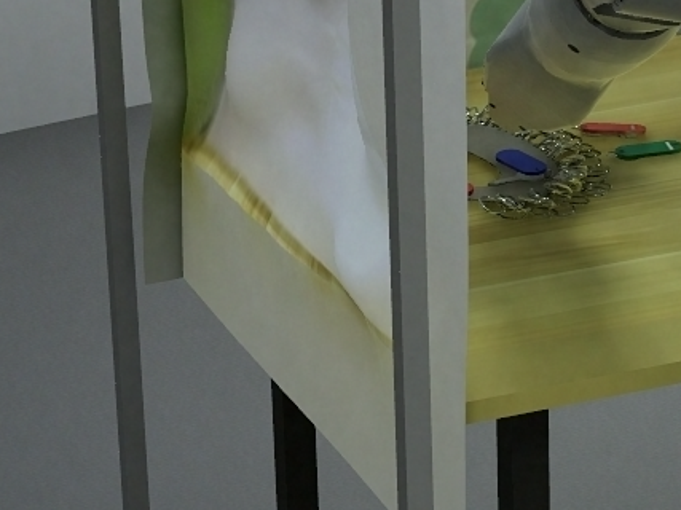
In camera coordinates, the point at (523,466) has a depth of 2.80m.
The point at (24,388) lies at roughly 4.51m from the camera.
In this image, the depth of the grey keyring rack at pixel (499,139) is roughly 3.18m.
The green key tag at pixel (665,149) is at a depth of 3.14m.
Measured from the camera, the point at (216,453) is 4.33m away.
